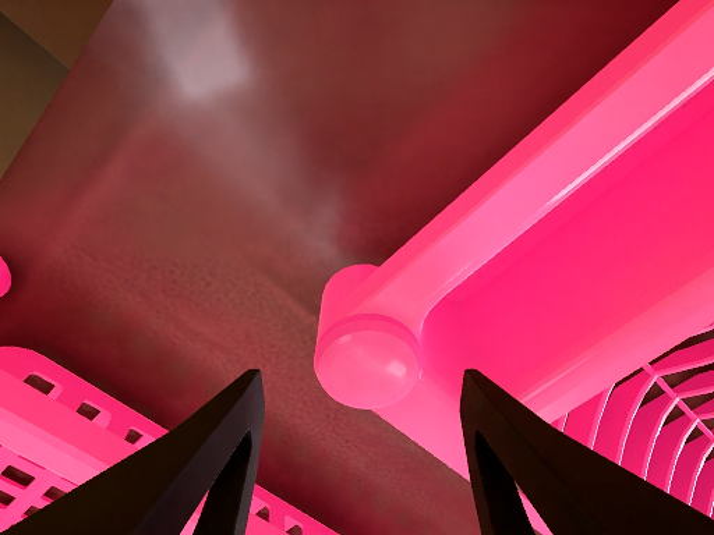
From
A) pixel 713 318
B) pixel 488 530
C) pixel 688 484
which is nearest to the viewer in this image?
pixel 488 530

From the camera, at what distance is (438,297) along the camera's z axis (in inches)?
4.68

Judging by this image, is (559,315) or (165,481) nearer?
(165,481)

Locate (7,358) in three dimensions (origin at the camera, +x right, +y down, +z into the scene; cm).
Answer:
(-13.8, 3.6, 17.9)

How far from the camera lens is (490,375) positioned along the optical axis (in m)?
0.148

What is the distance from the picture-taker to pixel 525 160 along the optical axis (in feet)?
0.339

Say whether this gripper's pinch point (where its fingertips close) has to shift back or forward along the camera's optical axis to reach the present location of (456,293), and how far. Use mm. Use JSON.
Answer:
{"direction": "forward", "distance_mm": 66}

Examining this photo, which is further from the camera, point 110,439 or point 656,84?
point 110,439

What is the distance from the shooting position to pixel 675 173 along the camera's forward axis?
14.2cm

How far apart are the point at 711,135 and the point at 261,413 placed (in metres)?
0.157

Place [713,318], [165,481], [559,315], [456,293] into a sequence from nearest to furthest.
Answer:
[165,481] < [713,318] < [559,315] < [456,293]

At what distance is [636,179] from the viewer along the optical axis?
0.152 m

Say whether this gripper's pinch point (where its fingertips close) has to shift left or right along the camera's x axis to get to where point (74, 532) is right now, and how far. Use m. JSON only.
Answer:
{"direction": "left", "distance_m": 0.034}

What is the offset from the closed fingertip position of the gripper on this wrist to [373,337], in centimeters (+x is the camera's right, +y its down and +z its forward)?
(0.3, -1.3, 0.0)

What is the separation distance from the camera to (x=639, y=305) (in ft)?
0.409

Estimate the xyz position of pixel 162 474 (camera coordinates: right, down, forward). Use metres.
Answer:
(-0.028, 0.029, 0.064)

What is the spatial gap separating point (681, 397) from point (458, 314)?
0.125 metres

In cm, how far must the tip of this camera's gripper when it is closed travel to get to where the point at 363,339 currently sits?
1.2

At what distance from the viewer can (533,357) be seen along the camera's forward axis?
0.460 feet

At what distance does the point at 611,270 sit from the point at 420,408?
7.2 cm

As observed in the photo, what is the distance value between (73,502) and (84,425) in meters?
0.119

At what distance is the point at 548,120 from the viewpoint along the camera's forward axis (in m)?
0.108

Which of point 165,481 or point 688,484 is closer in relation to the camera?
point 165,481

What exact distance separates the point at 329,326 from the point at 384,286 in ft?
0.061

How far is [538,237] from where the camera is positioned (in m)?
0.169

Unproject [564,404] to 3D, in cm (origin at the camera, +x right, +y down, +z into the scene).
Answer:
(6.2, 4.1, 13.5)

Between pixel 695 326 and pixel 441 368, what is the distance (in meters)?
0.069
